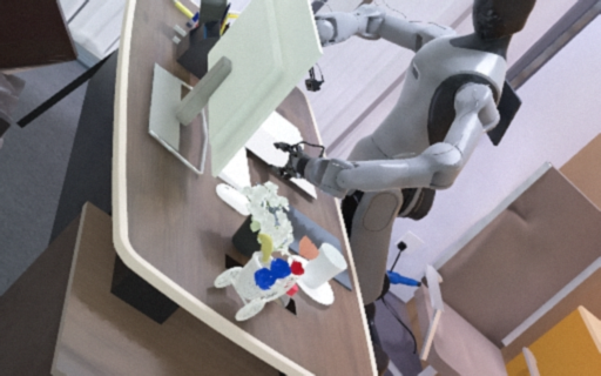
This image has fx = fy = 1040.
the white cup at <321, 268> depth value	8.7 ft
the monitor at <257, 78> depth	8.4 ft
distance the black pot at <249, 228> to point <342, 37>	3.9 ft
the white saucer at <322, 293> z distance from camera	9.0 ft
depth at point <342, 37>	11.6 ft
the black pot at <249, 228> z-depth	8.3 ft
